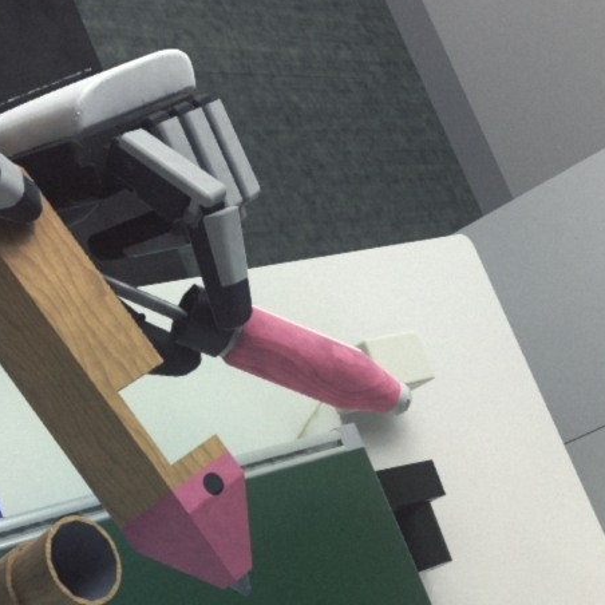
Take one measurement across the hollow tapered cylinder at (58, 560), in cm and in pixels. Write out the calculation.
Real size ≈ 5.8 cm
Edges: (13, 560), (120, 560)
Size in pixels = 120 − 13 = 107 px
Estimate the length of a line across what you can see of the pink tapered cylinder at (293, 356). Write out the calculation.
Real size ≈ 2.7 cm
Edges: (281, 386), (305, 327)
Size in pixels = √((305 − 281)² + (386 − 327)²) = 64 px
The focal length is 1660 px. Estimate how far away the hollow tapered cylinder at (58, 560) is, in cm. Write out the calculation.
Depth = focal length × real size / size in pixels = 1660 × 5.8 / 107 = 90.0 cm
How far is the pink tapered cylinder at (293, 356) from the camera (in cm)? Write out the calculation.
Depth = focal length × real size / size in pixels = 1660 × 2.7 / 64 = 70.0 cm
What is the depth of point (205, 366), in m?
1.688
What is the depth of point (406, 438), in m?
1.895
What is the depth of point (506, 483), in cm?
200.9
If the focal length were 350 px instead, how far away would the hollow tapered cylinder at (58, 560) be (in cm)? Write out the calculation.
Depth = focal length × real size / size in pixels = 350 × 5.8 / 107 = 19.0 cm
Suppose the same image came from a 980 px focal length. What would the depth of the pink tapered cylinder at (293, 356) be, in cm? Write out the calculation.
Depth = focal length × real size / size in pixels = 980 × 2.7 / 64 = 41.3 cm
